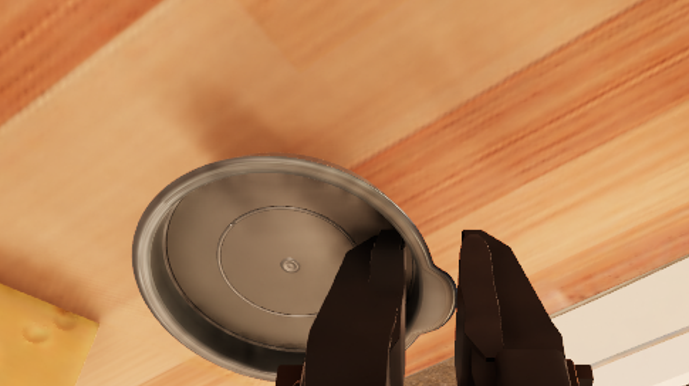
Query: How far are the tips of the gripper jaws from the yellow cheese wedge, in cm? A rough figure will do.
Result: roughly 13 cm
